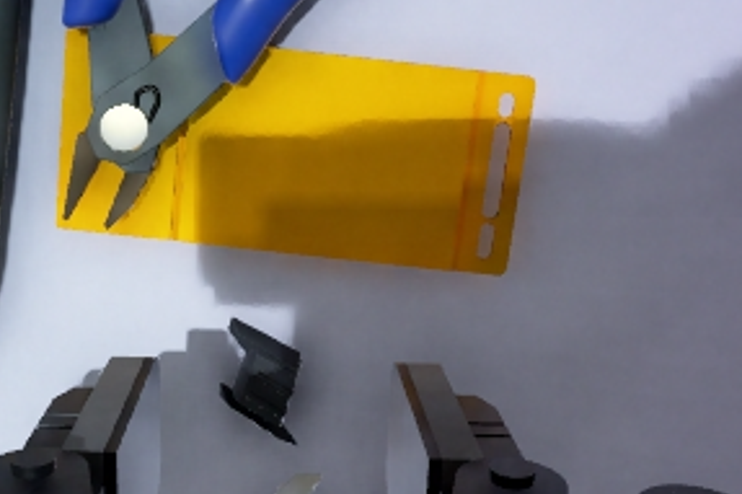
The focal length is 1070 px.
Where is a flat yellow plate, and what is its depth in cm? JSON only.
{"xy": [249, 151], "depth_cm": 19.3}
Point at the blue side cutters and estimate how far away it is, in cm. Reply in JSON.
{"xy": [125, 81], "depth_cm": 18.4}
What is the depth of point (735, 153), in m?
0.194
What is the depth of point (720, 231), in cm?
19.8
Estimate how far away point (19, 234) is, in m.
0.200
